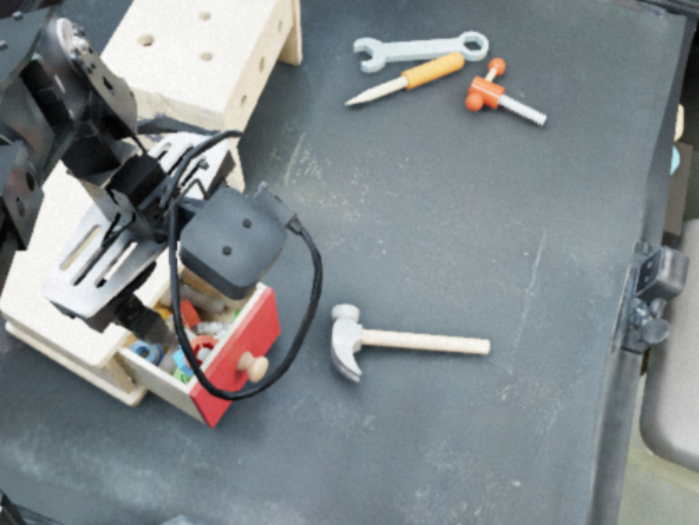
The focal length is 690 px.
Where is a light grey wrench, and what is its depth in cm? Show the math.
Location: (384, 51)
Edges: (369, 55), (488, 41)
Size in pixels = sqrt((488 - 369)^2 + (55 - 41)^2) = 120 px
Real size: about 14.6 cm
Depth = focal length * real size / size in pixels = 690 * 14.6 / 120 = 84.0 cm
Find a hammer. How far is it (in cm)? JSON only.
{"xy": [342, 330], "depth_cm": 65.0}
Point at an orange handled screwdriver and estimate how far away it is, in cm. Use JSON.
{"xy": [420, 76], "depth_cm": 78.9}
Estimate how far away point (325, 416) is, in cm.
64.6
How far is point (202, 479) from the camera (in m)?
0.61
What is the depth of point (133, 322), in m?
0.44
